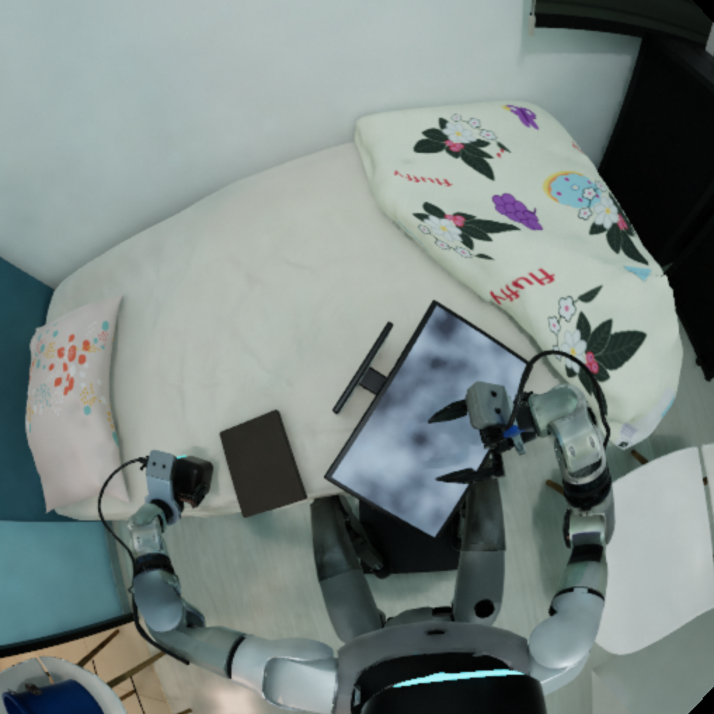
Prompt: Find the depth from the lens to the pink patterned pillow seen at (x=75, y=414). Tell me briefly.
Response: Estimated at 27.0 inches.

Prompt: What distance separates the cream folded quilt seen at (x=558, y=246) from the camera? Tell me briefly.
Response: 25.4 inches.

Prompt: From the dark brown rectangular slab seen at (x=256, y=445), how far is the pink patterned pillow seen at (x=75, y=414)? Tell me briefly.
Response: Somewhere around 20.1 inches.

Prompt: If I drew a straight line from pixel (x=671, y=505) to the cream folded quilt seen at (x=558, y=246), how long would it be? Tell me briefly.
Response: 26.8 inches or so.

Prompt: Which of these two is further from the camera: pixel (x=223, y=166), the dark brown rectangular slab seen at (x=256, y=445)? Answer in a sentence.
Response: The more distant is pixel (x=223, y=166).

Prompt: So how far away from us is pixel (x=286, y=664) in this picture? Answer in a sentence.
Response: It's 9.9 inches away.

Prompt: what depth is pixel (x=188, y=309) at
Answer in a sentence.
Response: The depth is 34.5 inches.

